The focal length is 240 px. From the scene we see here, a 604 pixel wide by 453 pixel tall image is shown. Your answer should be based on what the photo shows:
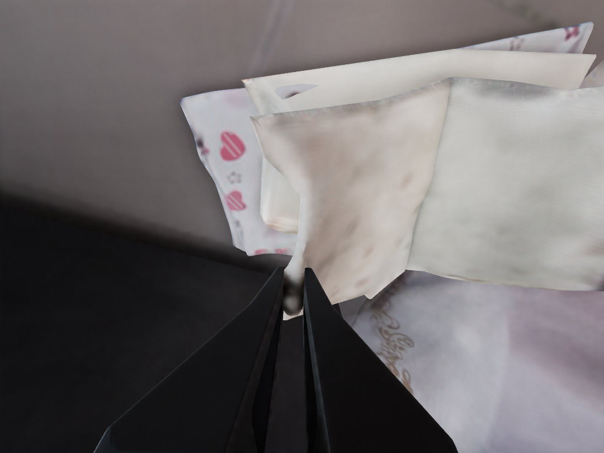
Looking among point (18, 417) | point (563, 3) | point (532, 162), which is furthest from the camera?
point (563, 3)

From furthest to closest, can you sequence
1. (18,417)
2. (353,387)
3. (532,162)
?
(532,162), (18,417), (353,387)

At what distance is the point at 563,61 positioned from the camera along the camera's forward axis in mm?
169

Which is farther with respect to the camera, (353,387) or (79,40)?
(79,40)

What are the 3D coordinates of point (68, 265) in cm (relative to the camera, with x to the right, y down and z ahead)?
(-17.8, 2.9, 18.3)

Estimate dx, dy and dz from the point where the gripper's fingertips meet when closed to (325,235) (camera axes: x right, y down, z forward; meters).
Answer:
(0.015, -0.019, 0.008)

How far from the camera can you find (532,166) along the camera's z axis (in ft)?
0.51

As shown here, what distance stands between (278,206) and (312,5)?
0.14 metres

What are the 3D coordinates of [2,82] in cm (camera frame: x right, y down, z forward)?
(-20.5, -9.8, 16.5)

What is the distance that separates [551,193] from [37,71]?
1.165ft

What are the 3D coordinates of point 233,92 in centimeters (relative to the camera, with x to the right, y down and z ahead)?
(-4.7, -9.2, 16.5)

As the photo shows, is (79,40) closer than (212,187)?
Yes

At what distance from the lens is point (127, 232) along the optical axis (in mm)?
260

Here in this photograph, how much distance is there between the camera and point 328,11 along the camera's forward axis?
6.47 inches

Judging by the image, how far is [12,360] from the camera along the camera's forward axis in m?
0.14

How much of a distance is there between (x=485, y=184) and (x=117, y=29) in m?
0.27

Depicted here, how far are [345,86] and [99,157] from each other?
21.0cm

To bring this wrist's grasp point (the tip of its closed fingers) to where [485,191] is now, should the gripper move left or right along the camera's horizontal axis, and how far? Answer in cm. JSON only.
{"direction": "right", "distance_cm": 13.6}

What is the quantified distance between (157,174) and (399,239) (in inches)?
8.85

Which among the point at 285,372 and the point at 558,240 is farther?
the point at 285,372

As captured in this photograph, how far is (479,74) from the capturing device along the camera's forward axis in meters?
0.17

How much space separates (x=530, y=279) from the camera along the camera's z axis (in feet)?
0.63

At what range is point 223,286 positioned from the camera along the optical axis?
242mm

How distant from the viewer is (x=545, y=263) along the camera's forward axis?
7.04 inches

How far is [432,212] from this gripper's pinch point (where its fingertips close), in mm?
142

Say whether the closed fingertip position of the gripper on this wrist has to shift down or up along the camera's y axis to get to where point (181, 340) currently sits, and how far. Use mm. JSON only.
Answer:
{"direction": "down", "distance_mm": 66}

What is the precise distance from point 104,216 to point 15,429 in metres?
0.18
